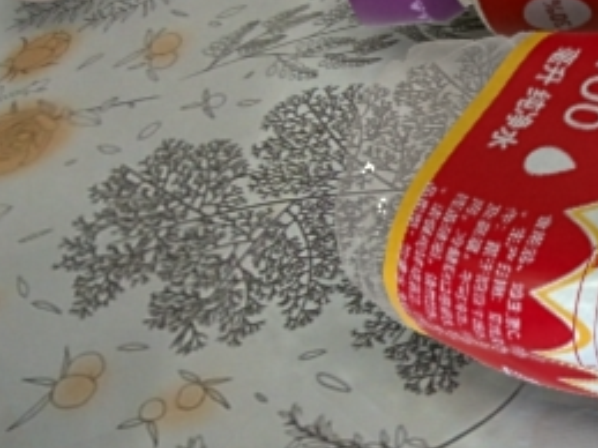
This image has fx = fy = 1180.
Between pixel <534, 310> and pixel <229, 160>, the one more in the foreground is pixel <534, 310>.
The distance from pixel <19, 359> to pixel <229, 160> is 72 millimetres.
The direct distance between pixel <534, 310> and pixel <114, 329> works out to 123 millimetres.
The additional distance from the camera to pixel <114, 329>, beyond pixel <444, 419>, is 47 millimetres.
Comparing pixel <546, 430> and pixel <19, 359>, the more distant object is pixel <19, 359>.
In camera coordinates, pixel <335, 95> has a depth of 321 millimetres.
